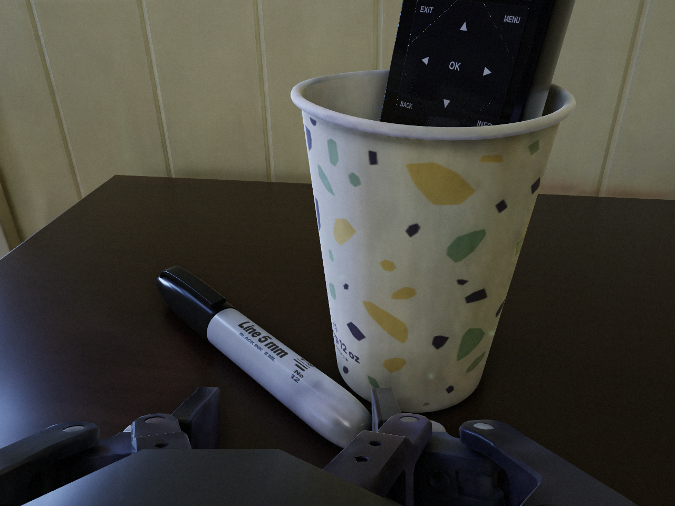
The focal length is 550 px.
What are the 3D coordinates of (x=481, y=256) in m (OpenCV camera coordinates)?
(0.044, 0.001, 0.166)

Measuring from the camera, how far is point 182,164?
0.438 metres

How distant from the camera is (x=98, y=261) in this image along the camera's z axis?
305 mm

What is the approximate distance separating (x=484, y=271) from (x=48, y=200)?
425 millimetres

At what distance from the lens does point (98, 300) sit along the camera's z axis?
271mm

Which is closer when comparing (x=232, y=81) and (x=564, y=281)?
(x=564, y=281)

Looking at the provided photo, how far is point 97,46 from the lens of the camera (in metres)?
0.401

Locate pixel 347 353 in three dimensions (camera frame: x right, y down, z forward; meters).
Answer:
(0.004, 0.038, 0.204)

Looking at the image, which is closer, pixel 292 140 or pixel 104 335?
pixel 104 335

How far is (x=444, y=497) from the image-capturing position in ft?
0.446

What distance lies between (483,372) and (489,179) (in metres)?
0.102

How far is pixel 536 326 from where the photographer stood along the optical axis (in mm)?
251

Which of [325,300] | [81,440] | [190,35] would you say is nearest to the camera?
[81,440]

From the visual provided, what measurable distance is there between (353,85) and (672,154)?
0.955 ft

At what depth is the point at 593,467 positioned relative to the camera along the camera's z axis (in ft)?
0.598

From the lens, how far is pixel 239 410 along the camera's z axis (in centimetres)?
20.6

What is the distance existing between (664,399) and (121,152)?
403mm
